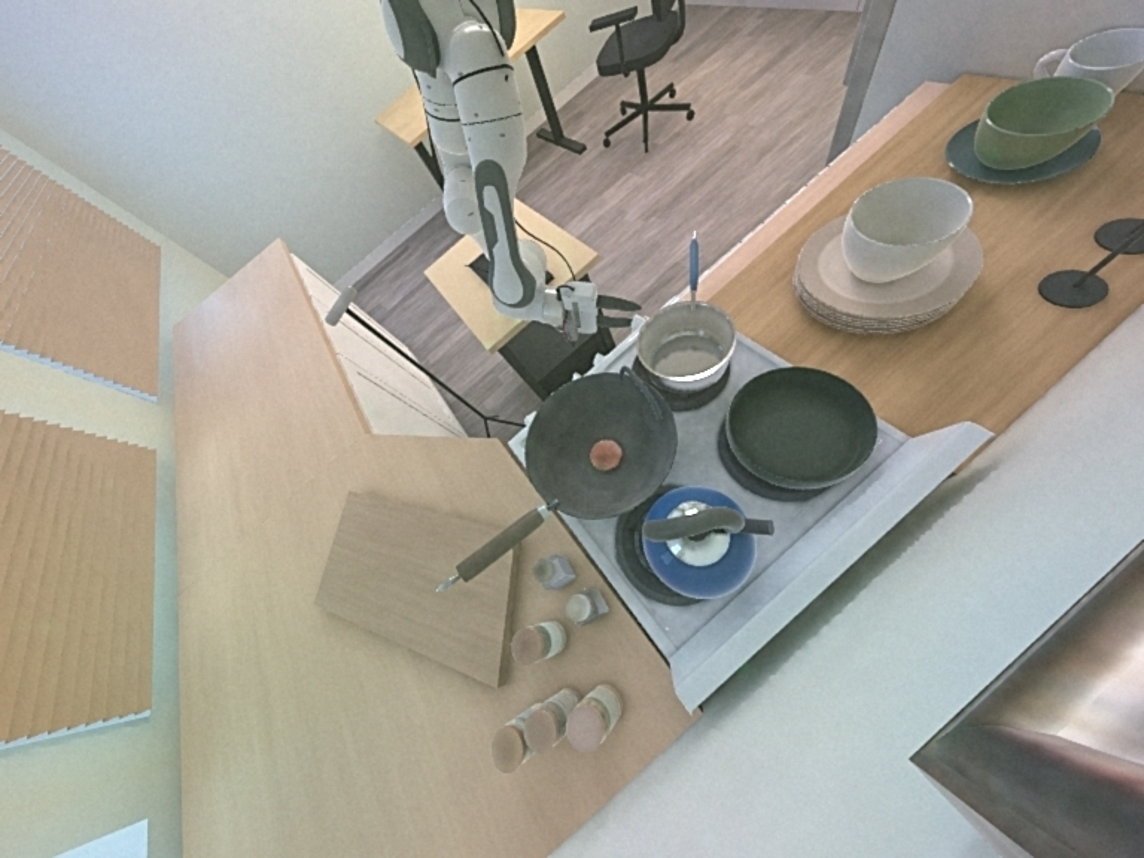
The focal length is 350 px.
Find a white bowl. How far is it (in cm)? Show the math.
Location: (913, 227)
Edges: (885, 183), (926, 265)
Apparent size = sqrt((926 - 885)**2 + (265 - 183)**2) = 92 px
Physical size ~ 15.6 cm
Distance from the camera = focal length * physical size / apparent size = 350 * 15.6 / 92 = 59.3 cm
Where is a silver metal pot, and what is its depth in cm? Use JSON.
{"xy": [690, 361], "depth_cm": 69.6}
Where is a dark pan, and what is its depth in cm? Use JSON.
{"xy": [775, 407], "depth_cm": 60.6}
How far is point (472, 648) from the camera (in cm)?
60.1
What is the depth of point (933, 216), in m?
0.586
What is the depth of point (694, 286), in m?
0.659
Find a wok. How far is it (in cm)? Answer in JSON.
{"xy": [553, 477], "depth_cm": 65.6}
